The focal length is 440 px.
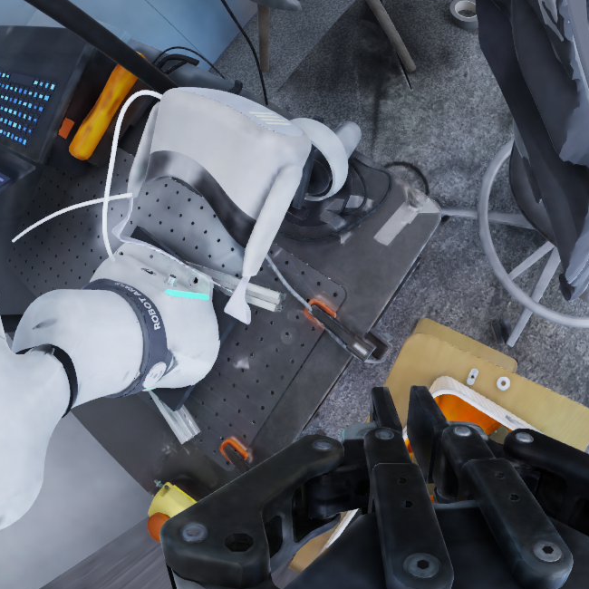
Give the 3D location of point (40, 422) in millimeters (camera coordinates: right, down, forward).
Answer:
(-185, 87, 273)

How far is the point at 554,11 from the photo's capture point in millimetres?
153

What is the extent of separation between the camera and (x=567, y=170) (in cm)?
26.1

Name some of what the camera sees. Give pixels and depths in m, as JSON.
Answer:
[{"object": "white rounded equipment", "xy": [245, 183], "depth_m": 0.376}, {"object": "dark cloth", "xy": [578, 205], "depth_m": 0.262}, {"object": "clamp", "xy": [363, 346], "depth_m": 0.498}, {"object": "white plastic basket", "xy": [444, 387], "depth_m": 0.453}, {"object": "laptop", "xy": [42, 71], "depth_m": 0.573}]

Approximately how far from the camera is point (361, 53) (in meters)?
1.330

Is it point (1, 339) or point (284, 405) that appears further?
point (284, 405)

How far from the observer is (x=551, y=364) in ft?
3.662

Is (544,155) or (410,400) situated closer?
(410,400)

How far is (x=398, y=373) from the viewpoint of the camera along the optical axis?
596 millimetres

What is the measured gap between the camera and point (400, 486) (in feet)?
0.289

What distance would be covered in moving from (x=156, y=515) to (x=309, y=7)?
1.627 metres

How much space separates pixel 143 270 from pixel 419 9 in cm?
135.9

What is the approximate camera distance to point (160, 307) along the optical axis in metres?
0.470

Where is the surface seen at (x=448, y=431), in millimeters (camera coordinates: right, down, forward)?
(46, 40, 120)

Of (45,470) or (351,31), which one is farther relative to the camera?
(351,31)

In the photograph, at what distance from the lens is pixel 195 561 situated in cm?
7.3

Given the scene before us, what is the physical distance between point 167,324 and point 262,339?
0.146 meters

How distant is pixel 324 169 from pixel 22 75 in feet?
1.841
